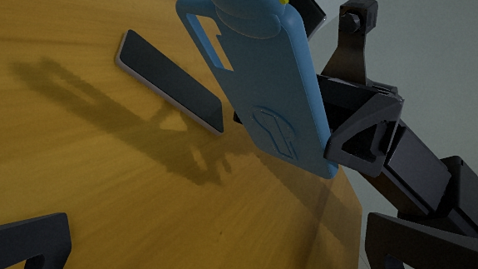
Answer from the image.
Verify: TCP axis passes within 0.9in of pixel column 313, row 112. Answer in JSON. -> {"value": false}
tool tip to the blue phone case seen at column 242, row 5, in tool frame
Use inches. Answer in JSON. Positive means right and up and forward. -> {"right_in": 0.3, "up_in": 3.0, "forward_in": 2.1}
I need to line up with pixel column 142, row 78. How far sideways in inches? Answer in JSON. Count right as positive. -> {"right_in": -4.0}
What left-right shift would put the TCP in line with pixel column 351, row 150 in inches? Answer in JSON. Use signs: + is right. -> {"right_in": 4.3}
